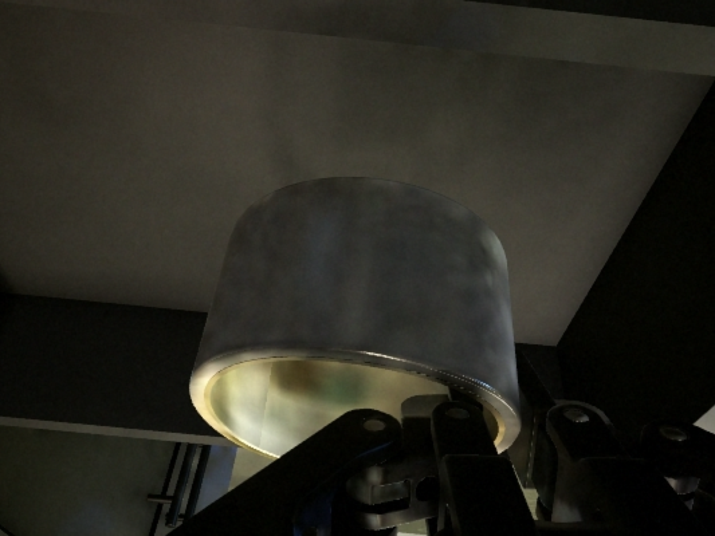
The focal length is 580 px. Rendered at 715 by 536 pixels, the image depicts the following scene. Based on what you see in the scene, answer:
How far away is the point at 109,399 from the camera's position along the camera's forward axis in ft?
1.12

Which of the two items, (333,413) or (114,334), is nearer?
(333,413)

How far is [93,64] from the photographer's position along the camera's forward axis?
0.25m

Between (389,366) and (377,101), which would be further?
(377,101)

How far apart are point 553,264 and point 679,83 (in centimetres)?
11.7

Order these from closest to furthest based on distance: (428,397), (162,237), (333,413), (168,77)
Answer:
(428,397) → (333,413) → (168,77) → (162,237)

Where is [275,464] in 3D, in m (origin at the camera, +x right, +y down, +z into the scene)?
(-0.015, 0.035, 0.105)

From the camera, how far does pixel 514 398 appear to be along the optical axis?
134 mm

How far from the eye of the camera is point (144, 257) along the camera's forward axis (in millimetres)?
347

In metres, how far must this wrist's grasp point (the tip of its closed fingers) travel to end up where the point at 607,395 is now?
0.16

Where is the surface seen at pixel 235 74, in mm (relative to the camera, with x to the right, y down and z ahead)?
(-52, -82, 248)

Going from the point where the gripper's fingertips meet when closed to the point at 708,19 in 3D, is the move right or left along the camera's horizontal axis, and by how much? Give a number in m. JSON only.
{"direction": "right", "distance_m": 0.047}

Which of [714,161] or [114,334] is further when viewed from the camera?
[114,334]

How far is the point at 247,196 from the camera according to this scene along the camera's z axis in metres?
0.30

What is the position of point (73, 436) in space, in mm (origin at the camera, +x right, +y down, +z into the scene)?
(-230, 136, 478)

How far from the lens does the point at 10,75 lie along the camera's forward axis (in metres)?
0.26

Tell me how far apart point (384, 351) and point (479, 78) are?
0.16 m

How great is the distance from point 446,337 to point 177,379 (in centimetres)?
26.5

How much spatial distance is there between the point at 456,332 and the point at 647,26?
8.4 cm

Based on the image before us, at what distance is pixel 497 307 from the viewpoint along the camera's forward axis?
0.467ft

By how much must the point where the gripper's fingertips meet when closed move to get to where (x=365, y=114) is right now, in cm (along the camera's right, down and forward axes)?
(-3.2, -10.1, 8.7)

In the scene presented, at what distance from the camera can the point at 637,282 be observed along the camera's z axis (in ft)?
0.91

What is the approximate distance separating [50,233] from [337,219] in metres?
0.26

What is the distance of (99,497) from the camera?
1.783 feet

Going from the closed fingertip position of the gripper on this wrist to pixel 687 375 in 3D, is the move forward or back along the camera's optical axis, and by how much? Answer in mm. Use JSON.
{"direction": "forward", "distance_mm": 58}

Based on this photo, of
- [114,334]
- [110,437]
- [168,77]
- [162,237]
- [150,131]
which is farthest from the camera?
[110,437]

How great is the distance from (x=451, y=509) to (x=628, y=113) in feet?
0.69
